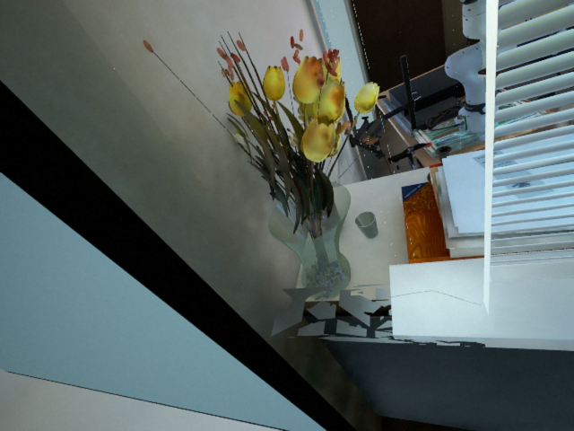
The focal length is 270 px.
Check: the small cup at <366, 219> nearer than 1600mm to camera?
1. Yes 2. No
1

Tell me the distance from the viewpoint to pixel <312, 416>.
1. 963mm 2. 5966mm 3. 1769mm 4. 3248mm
1

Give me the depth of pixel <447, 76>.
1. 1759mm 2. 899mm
1

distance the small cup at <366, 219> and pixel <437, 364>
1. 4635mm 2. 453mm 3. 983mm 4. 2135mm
2

